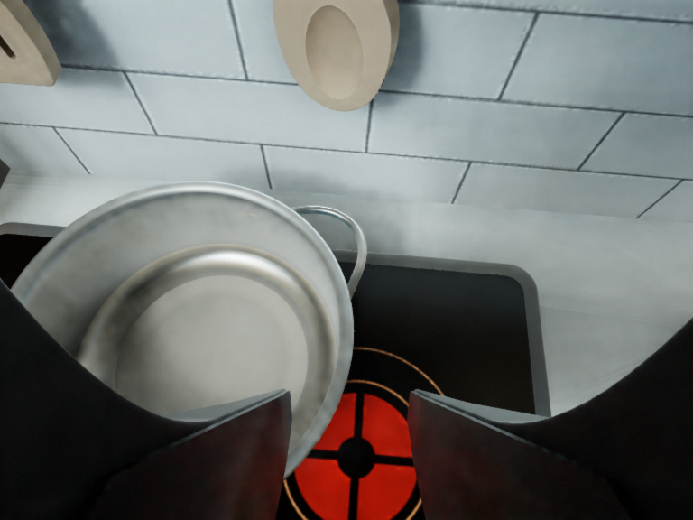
> How far does the camera sit from point [510, 501]?
53 mm
> How far away from the viewer does point [586, 267] sit?
224 mm
> Determine whether point [484, 213] is positioned farther from the camera than point [615, 367].
Yes
